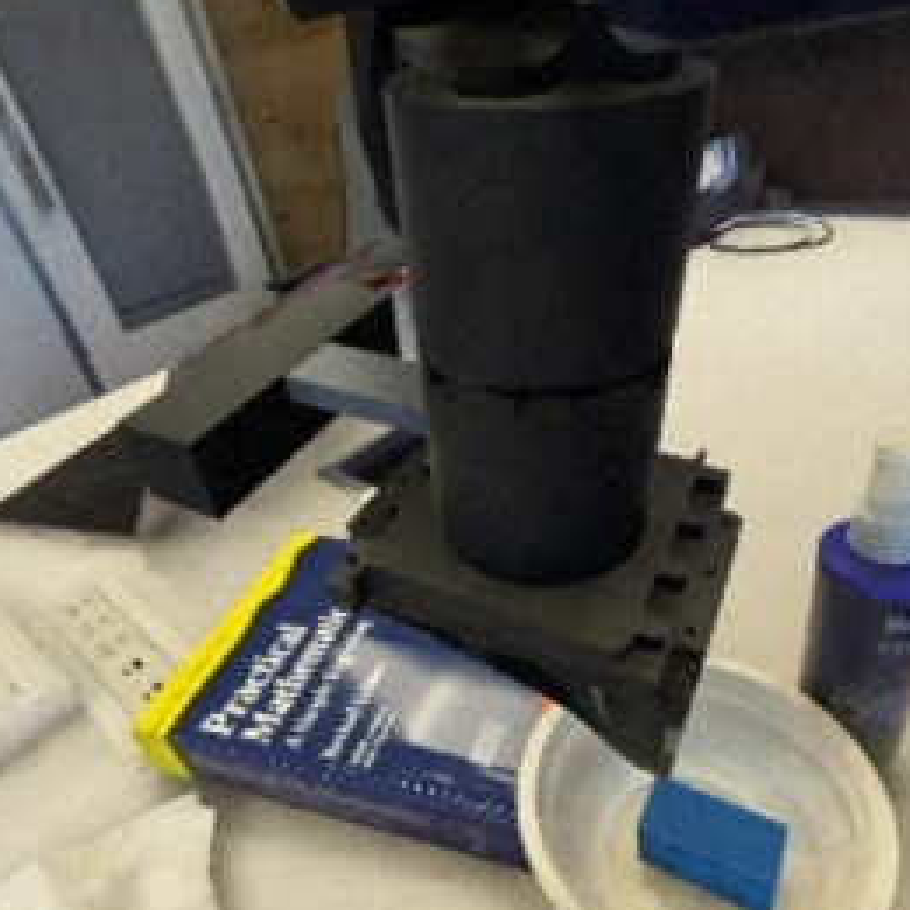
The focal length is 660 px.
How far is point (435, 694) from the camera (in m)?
0.373
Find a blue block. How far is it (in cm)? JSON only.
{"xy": [743, 873], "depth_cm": 28.2}
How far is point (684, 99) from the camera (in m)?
0.100
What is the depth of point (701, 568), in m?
0.170
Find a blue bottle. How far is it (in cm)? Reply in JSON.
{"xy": [901, 582], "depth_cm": 26.7}
